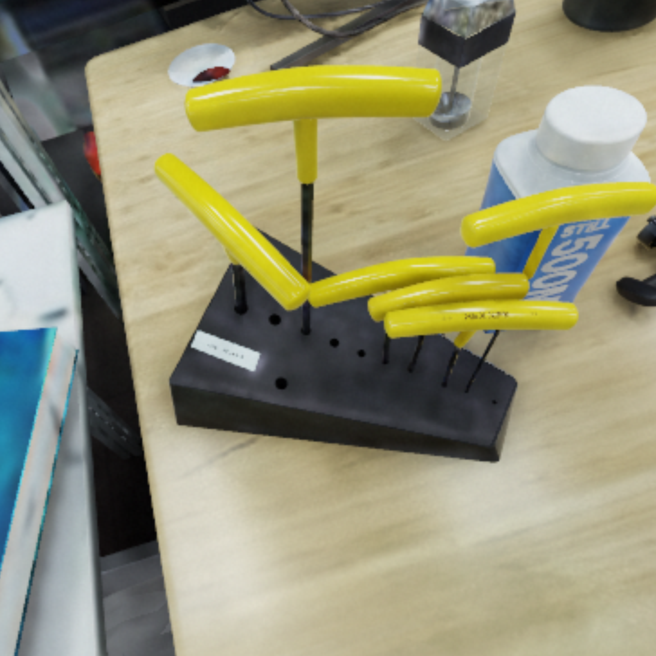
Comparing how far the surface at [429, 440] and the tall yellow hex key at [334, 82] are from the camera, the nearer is the tall yellow hex key at [334, 82].
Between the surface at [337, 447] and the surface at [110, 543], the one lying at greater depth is the surface at [110, 543].
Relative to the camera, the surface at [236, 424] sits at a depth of 0.327 m.
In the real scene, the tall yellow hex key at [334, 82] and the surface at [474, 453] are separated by 0.235 m, point to point.
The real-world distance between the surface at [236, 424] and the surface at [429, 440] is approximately 0.115 m.
